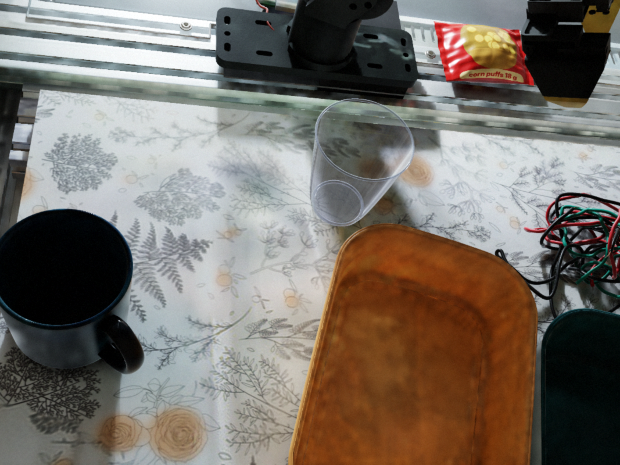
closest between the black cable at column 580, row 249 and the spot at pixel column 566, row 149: the black cable at column 580, row 249
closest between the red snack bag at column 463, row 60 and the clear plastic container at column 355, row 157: the clear plastic container
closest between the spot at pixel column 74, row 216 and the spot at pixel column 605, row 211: the spot at pixel column 74, row 216
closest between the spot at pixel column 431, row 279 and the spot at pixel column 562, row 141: the spot at pixel column 431, row 279
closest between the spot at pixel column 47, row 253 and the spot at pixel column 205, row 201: the spot at pixel column 47, row 253
